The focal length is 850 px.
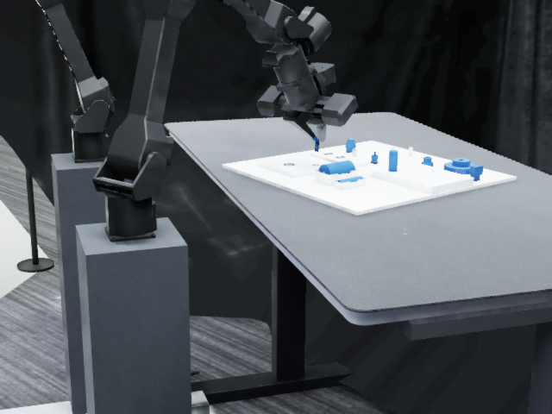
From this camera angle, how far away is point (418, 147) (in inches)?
70.94

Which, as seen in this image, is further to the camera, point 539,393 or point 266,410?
point 266,410

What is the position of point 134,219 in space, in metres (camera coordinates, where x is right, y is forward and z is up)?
(-0.198, 1.200, -0.018)

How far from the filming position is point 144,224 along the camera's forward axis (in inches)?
47.76

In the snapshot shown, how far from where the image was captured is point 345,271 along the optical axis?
109.0 cm

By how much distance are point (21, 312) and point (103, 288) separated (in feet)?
5.799

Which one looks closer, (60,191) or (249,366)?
(60,191)

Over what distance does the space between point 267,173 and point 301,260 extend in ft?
1.468

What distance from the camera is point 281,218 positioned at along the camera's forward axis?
130.8cm

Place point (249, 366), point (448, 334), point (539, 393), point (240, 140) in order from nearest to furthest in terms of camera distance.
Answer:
point (448, 334) → point (539, 393) → point (240, 140) → point (249, 366)

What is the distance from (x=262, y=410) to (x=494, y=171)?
975 mm

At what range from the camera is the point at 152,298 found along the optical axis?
1195 mm

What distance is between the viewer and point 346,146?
1721 millimetres

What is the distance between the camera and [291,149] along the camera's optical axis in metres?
1.778

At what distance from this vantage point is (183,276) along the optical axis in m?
1.200

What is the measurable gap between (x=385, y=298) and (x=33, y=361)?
172.3 cm

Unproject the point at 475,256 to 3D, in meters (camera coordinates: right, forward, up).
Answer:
(0.268, 1.147, -0.067)
